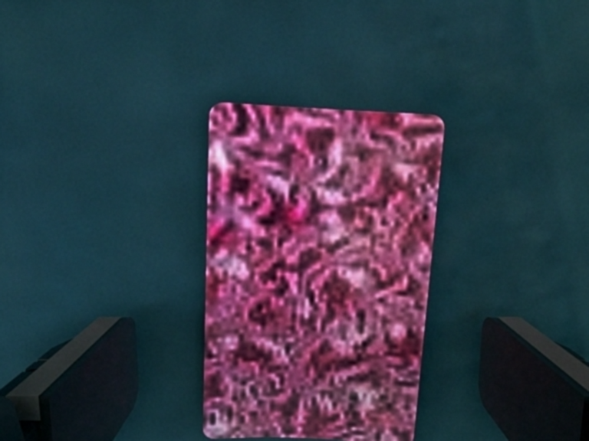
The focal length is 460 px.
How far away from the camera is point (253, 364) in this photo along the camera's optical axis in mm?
118

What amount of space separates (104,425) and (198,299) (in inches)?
1.43

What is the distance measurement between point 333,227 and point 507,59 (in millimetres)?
57

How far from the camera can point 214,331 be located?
0.12 meters

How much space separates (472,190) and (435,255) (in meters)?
0.02

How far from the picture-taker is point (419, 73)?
0.11 meters

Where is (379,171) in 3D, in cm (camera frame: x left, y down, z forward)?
(-2.1, -1.2, 11.1)

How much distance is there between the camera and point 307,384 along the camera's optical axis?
12.0cm

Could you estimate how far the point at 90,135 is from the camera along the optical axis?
11.0cm

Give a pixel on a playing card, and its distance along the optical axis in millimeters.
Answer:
(297, 285), 116 millimeters

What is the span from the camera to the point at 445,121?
0.11 meters

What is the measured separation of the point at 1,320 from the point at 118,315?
0.03 m

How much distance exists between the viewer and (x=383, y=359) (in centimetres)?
11.8

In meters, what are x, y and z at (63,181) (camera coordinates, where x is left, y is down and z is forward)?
(0.057, -0.010, 0.112)

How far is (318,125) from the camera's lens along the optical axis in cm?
10.9
